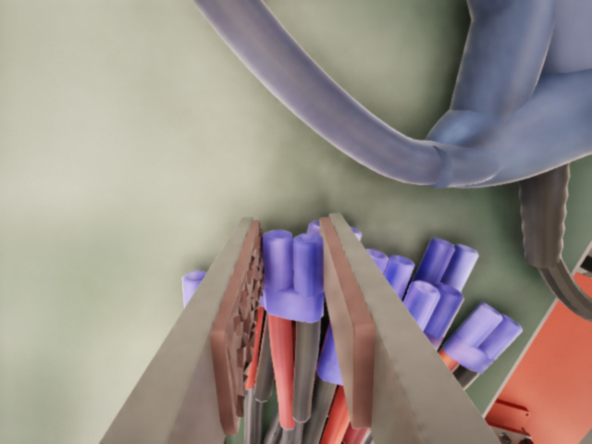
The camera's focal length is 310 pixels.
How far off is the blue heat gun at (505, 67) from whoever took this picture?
approx. 6.4 centimetres
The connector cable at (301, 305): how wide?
approx. 1.6 centimetres
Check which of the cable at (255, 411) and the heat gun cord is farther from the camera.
the cable
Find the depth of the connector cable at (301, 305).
approx. 9.0 centimetres
